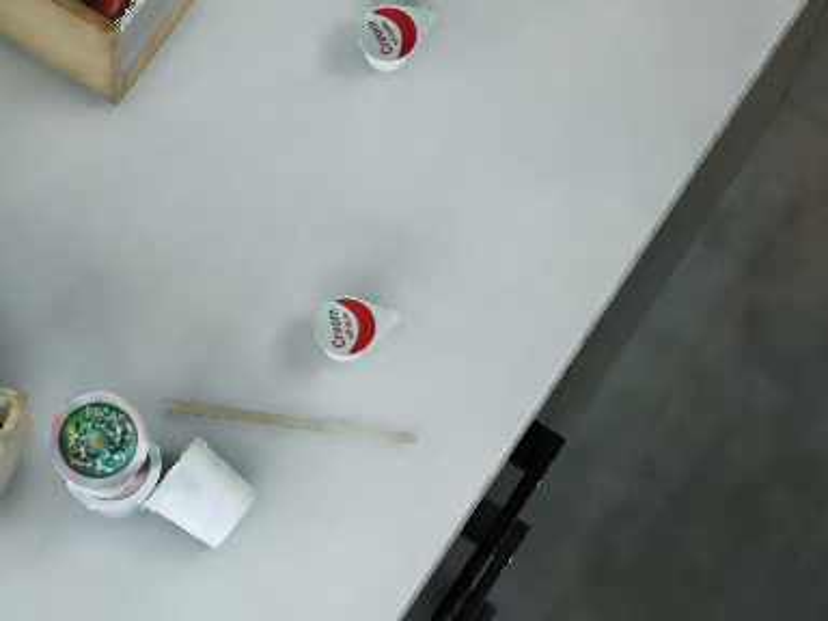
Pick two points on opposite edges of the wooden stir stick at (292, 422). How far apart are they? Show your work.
True span ≈ 14.0 cm
Endpoints: (159, 403), (415, 440)
Span in the image = √((415 − 159)² + (440 − 403)²) = 259 px
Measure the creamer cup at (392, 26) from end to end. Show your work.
True span ≈ 3.8 cm
Endpoints: (369, 62), (406, 6)
Span in the image = √((406 − 369)² + (62 − 6)²) = 67 px
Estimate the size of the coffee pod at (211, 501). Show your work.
True span ≈ 4.5 cm
Endpoints: (169, 470), (237, 521)
Span in the image = √((237 − 169)² + (521 − 470)²) = 85 px
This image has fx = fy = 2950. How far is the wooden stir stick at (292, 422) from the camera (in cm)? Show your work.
Depth = focal length × true span / span in the image = 2950 × 14.0 / 259 = 159.5 cm
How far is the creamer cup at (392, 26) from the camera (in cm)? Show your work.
Depth = focal length × true span / span in the image = 2950 × 3.8 / 67 = 167.3 cm
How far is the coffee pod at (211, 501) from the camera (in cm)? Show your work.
Depth = focal length × true span / span in the image = 2950 × 4.5 / 85 = 156.2 cm
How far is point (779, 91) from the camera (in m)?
2.38
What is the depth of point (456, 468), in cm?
160.3
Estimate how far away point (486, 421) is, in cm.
161.3
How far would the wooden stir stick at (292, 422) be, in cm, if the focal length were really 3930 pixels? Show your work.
Depth = focal length × true span / span in the image = 3930 × 14.0 / 259 = 212.4 cm
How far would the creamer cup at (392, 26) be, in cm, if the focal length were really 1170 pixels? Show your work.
Depth = focal length × true span / span in the image = 1170 × 3.8 / 67 = 66.4 cm
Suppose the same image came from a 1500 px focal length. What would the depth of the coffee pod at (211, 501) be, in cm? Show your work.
Depth = focal length × true span / span in the image = 1500 × 4.5 / 85 = 79.4 cm
